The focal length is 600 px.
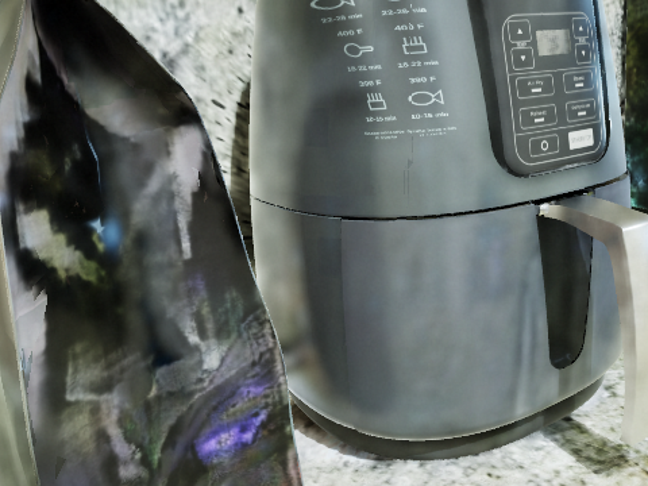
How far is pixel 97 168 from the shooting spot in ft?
0.861

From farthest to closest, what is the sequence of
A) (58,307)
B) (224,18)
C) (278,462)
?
(224,18) > (278,462) > (58,307)

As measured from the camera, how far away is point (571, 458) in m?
0.375

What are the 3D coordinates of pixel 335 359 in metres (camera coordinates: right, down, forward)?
(0.008, 0.074, 0.381)

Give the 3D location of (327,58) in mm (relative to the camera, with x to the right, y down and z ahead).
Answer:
(2, -107, 348)

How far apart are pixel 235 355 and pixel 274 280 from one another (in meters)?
0.148

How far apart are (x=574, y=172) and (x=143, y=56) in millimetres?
251

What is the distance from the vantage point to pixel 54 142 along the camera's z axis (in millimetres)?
237

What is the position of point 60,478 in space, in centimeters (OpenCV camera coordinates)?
(-10.3, 9.2, 24.1)

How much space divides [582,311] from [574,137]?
0.373ft

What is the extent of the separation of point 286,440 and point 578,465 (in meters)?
0.198

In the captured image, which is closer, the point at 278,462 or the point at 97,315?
the point at 97,315

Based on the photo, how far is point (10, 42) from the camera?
21.5cm

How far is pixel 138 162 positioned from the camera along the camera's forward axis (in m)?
0.271

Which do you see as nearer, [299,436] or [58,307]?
[58,307]

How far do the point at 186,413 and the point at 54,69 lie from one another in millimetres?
159

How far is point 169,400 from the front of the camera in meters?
0.279

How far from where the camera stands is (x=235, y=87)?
532mm

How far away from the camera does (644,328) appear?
12.28 inches

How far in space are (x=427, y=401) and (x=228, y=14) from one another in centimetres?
36.3

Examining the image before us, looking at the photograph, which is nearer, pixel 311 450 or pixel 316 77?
pixel 316 77

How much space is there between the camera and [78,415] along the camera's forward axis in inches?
9.75

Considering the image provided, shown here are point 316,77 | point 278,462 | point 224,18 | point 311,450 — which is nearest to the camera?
point 278,462
